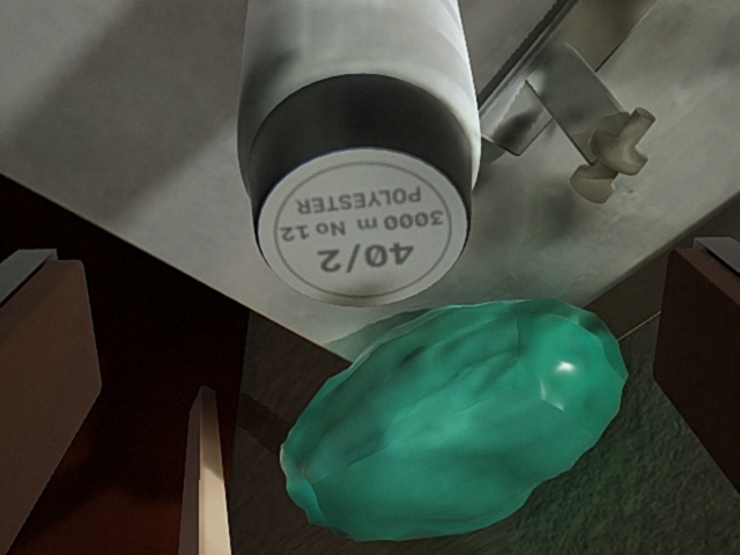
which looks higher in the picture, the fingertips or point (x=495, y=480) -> The fingertips.
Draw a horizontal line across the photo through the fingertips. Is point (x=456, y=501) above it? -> No.
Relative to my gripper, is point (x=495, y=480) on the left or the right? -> Right.
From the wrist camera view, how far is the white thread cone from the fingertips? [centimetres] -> About 3.9 cm.
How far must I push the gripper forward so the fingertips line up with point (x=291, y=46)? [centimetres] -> About 4.6 cm.
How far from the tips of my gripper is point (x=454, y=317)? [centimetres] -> About 19.6 cm.
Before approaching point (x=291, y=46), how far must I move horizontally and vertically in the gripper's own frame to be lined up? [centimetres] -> Left 1.1 cm, then up 2.3 cm.
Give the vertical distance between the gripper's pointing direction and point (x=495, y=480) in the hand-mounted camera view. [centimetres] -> Down 13.3 cm.
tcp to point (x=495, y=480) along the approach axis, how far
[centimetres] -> About 15.4 cm.
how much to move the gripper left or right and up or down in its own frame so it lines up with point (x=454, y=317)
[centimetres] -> Right 3.3 cm, then down 8.0 cm.
